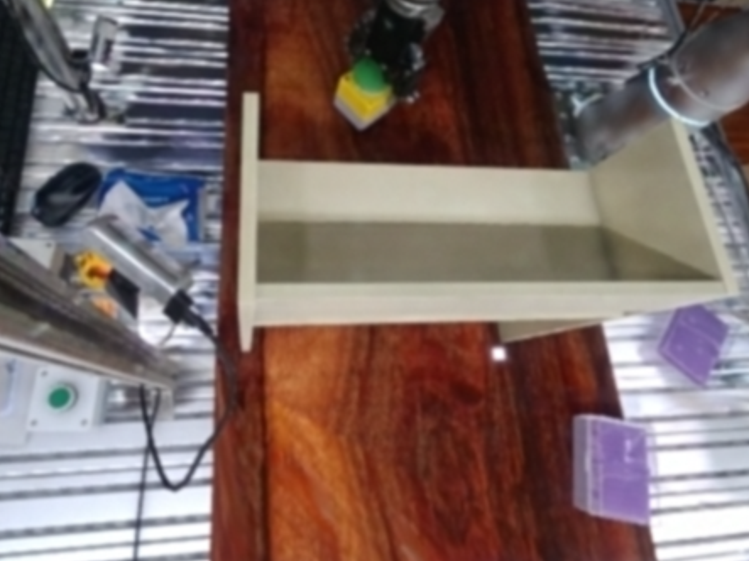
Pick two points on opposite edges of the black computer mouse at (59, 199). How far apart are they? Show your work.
True size: about 10.8 cm
Endpoints: (38, 221), (93, 165)
Size in pixels = sqrt((93 - 38)^2 + (221 - 165)^2) = 78 px
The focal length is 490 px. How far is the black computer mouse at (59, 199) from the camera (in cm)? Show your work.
Distance = focal length * true size / size in pixels = 490 * 10.8 / 78 = 67.8 cm
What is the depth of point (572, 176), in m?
0.551
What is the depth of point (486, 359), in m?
0.734
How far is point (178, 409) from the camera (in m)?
0.645
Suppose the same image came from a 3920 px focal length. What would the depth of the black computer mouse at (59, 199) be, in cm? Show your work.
Distance = focal length * true size / size in pixels = 3920 * 10.8 / 78 = 542.8 cm
